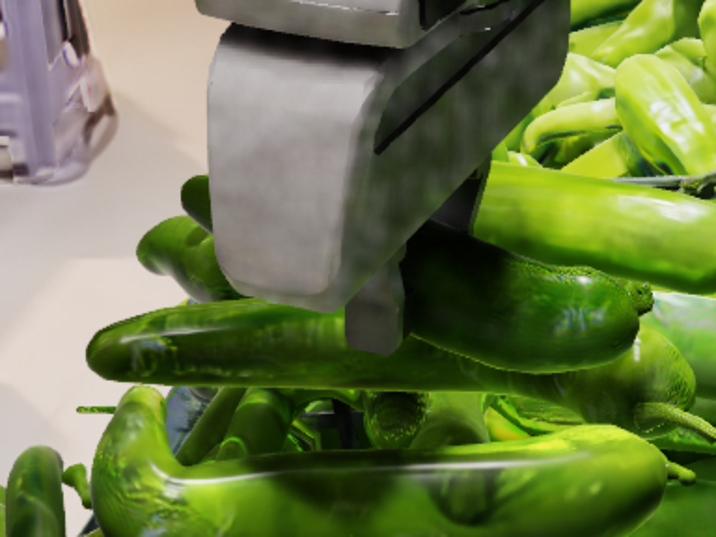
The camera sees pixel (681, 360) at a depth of 70.8 cm.
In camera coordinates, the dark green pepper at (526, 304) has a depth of 66.4 cm.
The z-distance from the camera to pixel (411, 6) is 55.2 cm.
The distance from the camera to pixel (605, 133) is 116.0 cm.
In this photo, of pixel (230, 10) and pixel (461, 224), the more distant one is pixel (461, 224).
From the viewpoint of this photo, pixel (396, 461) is 64.0 cm away.
